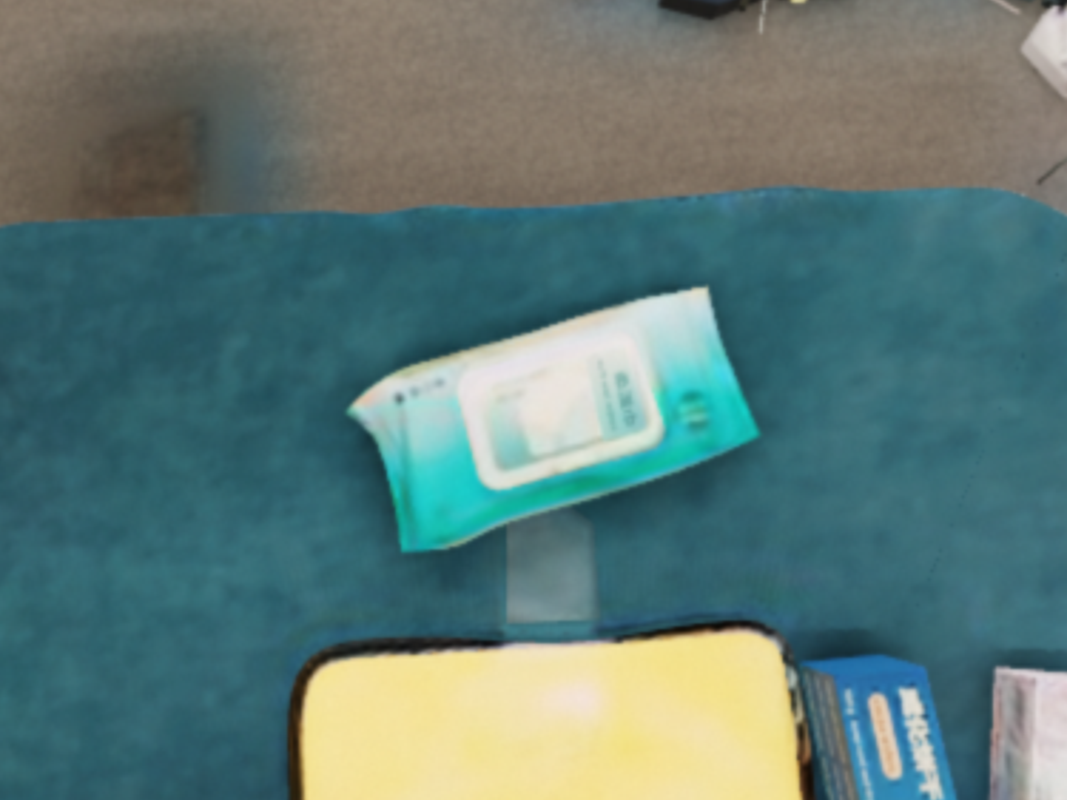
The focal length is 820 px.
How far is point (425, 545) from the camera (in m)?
0.455
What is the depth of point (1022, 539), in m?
0.483
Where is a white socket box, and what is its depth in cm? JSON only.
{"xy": [1054, 58], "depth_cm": 123.4}
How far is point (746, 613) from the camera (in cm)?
48.0
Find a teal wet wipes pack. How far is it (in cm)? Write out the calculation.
Location: (581, 414)
Opposite edges: (387, 471), (727, 356)
Span in pixels = sqrt((727 - 387)**2 + (471 - 356)**2) = 359 px
Real span ~ 20.5 cm
Depth = focal length * real span / span in pixels = 820 * 20.5 / 359 = 46.8 cm
